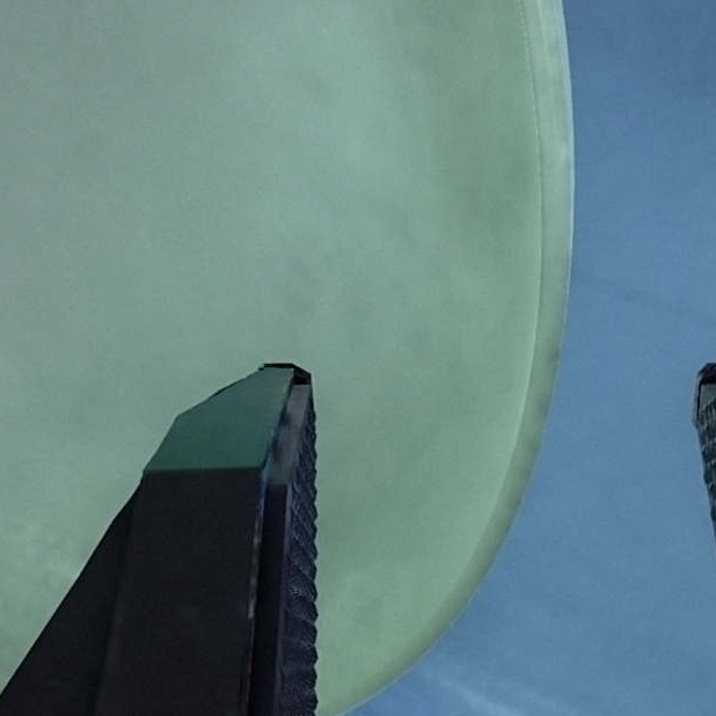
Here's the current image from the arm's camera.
The point at [265, 141] is at a depth of 14.9 cm.
A string stretched from the point at [698, 130] to the point at [265, 141] would measure 5.4 cm.
The camera's distance to the point at [476, 41] comes out to 12.5 cm.
The range from the camera to the point at [333, 380] is 16.0 cm.
